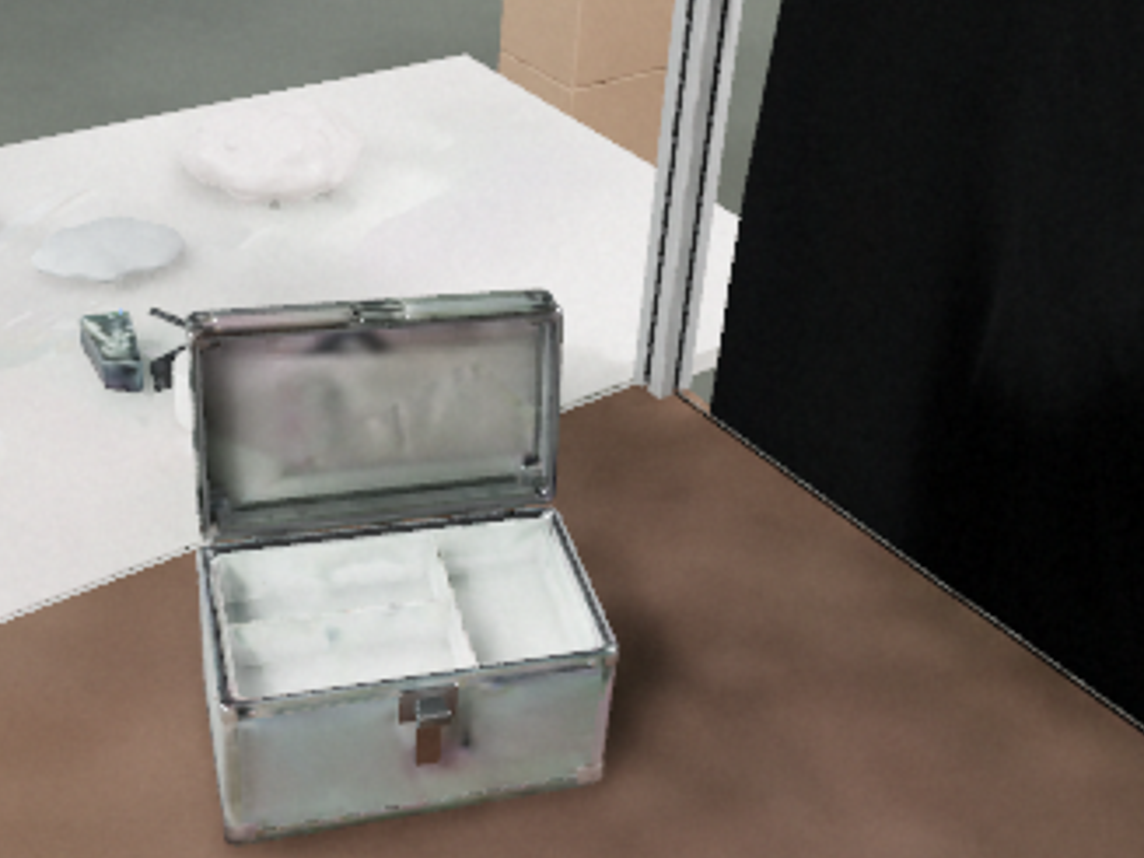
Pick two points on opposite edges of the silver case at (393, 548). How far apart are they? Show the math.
Actual size ≈ 33.1 cm
Endpoints: (360, 301), (430, 812)
Apparent size = sqrt((430 - 360)^2 + (812 - 301)^2) = 516 px
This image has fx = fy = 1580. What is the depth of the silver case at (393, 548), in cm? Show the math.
Distance = focal length * actual size / apparent size = 1580 * 33.1 / 516 = 101.4 cm
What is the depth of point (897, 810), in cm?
107.4
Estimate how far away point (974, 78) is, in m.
1.15
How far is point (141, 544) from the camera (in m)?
1.22
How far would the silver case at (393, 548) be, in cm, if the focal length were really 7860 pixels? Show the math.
Distance = focal length * actual size / apparent size = 7860 * 33.1 / 516 = 504.2 cm
